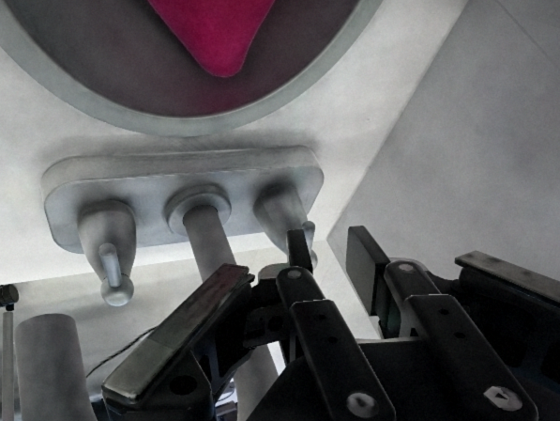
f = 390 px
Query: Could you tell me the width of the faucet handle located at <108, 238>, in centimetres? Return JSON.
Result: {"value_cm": 2.4}
